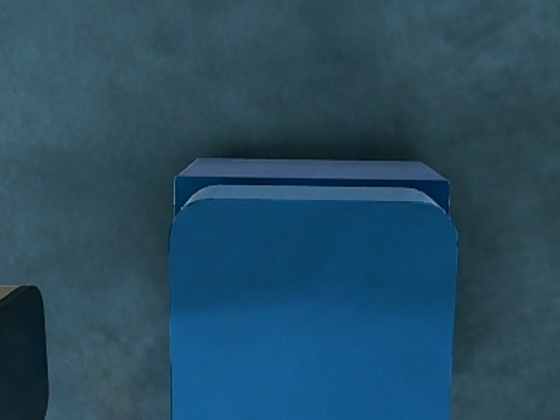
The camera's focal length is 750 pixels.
As for pixel [375, 328] and pixel [508, 12], the farther away is pixel [508, 12].
The blue block near [349, 249] sits 6in from the camera.
By my estimate, pixel [178, 394] is 6in from the camera.
